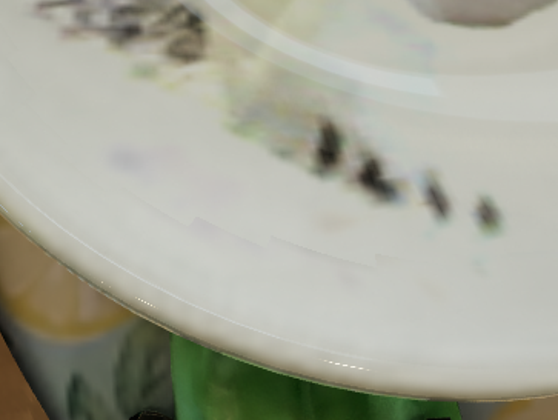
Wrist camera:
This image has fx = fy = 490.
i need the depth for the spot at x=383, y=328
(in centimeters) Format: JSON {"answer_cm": 8.0}
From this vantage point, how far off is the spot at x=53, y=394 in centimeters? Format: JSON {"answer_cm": 14.0}
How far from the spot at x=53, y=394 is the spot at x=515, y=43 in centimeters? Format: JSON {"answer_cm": 18.8}
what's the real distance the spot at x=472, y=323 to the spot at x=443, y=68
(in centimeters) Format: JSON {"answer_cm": 8.3}
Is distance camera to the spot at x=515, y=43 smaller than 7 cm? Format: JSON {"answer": false}
